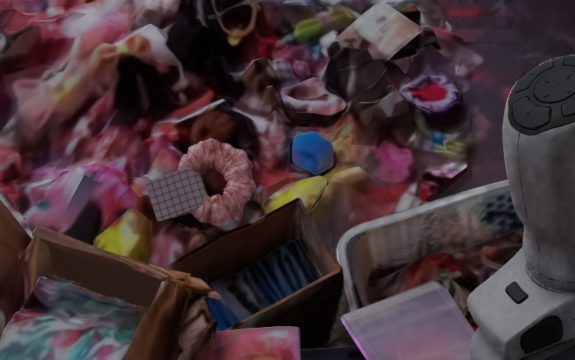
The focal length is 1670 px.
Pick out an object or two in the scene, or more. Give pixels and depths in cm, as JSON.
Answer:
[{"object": "red-centred hexagon", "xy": [437, 89], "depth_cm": 169.0}, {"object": "plaid rounded square", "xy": [171, 200], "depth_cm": 161.4}]

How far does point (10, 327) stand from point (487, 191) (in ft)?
1.50

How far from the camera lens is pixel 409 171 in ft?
5.38

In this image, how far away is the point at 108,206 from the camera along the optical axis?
5.291ft

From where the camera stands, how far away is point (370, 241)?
5.016 ft

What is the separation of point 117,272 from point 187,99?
1.055 feet

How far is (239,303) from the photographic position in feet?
4.88

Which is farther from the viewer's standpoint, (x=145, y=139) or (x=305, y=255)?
(x=145, y=139)

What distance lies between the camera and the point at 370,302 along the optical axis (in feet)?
5.06

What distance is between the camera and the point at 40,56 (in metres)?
1.68

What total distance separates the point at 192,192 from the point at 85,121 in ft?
0.47

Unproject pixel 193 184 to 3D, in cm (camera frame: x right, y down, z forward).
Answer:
(-9.1, 0.4, 161.5)

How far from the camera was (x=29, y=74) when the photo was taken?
168.0 centimetres

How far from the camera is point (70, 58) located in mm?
1664

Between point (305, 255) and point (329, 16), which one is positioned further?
point (329, 16)

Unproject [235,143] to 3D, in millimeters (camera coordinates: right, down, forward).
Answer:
(-51, -36, 1645)

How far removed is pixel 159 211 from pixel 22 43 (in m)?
0.23
